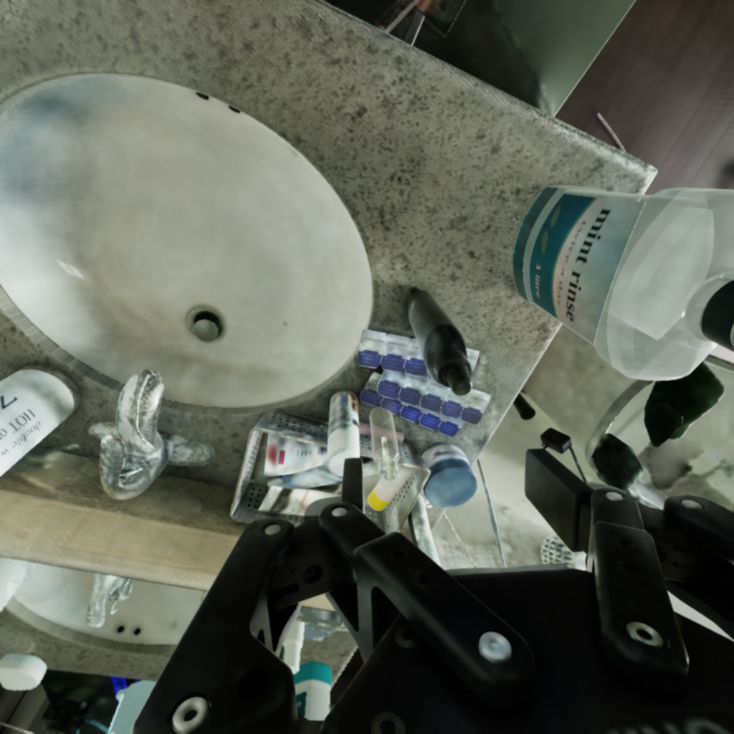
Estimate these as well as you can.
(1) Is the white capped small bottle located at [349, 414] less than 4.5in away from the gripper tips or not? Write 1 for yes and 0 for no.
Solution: 0
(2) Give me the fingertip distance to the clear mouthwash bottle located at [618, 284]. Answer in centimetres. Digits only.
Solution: 18.9
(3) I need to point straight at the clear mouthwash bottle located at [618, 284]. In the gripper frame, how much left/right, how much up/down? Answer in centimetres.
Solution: 13.9 to the right; 7.9 up
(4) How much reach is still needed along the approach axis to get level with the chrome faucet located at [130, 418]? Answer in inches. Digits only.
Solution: 9.3
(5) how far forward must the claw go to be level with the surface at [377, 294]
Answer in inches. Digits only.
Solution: 11.3
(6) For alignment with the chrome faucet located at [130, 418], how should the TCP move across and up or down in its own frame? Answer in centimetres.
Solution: 27.1 to the left; 5.5 down
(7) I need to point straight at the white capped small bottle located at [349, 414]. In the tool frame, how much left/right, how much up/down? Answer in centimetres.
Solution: 4.3 to the left; 6.4 down
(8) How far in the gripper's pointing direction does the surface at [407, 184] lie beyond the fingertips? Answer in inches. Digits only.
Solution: 10.1
